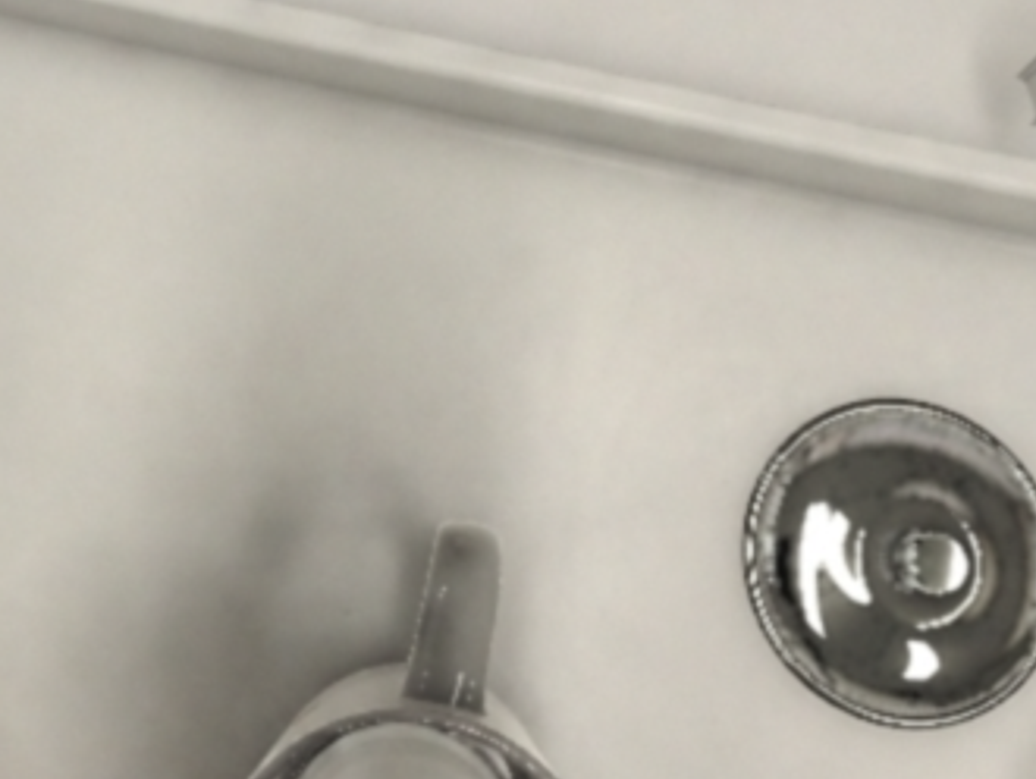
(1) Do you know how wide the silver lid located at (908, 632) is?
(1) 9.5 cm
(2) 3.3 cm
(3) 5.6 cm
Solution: (1)
